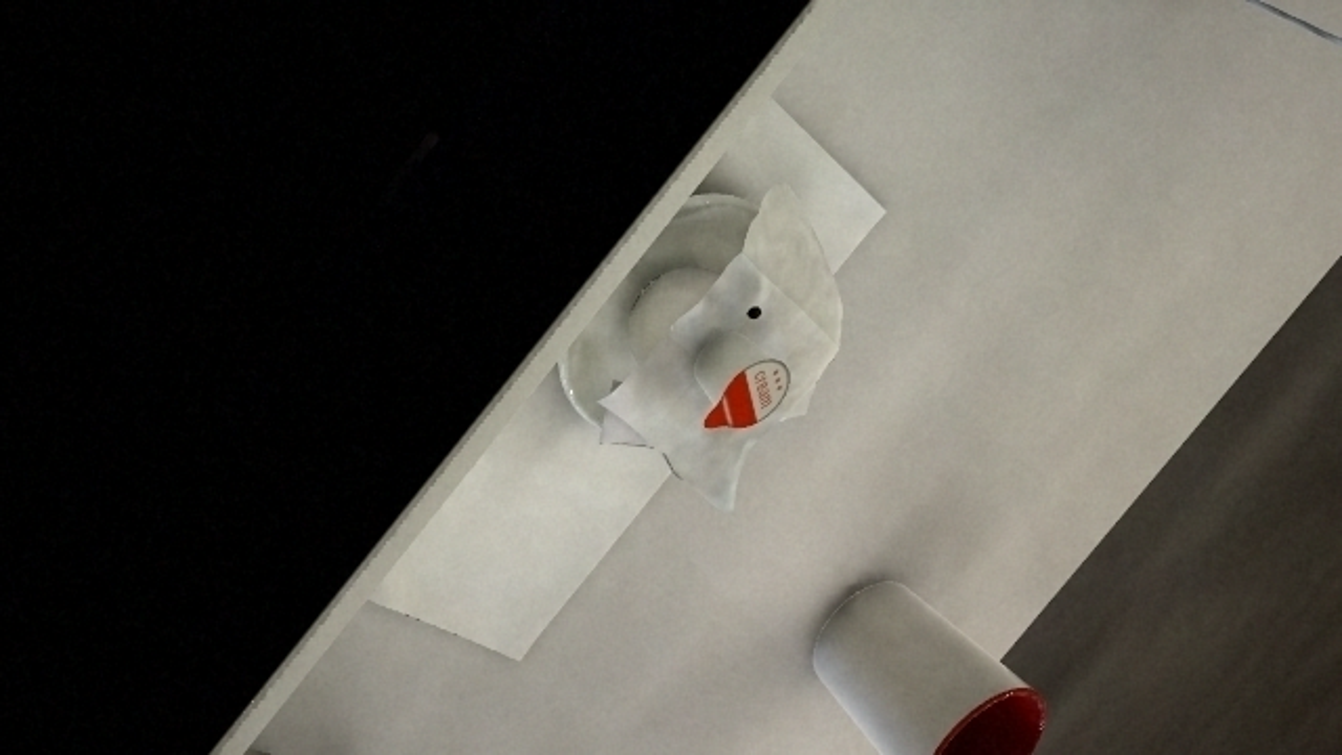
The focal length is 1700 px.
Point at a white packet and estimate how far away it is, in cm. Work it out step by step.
Pixel: (751, 382)
Endpoints: (696, 379), (790, 379)
Apparent size = 790 - 696 = 94 px
Physical size ~ 4.0 cm
Depth = focal length * physical size / apparent size = 1700 * 4.0 / 94 = 72.3 cm
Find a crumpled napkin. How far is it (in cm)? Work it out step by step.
Pixel: (648, 418)
Endpoints: (664, 459), (819, 242)
Apparent size = sqrt((819 - 664)**2 + (459 - 242)**2) = 267 px
Physical size ~ 11.8 cm
Depth = focal length * physical size / apparent size = 1700 * 11.8 / 267 = 75.1 cm
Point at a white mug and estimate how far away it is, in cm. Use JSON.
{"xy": [888, 697], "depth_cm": 93.1}
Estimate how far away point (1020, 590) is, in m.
1.09
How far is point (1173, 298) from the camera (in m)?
1.01
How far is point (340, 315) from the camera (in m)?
0.67
